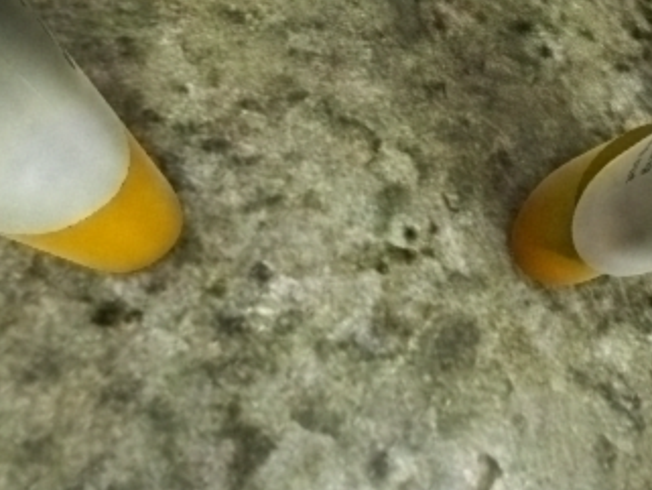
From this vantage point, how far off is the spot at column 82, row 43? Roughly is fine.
About 4 inches.
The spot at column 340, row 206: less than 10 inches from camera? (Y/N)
Y.
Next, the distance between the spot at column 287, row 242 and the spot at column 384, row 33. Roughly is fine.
3 inches or so.
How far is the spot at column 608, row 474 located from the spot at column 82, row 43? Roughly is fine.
Best guess: 6 inches.
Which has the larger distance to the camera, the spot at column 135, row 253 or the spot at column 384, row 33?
That would be the spot at column 384, row 33.
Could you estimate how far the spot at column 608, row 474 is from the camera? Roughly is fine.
Looks like 3 inches.
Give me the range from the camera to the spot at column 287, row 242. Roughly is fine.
Close to 4 inches.
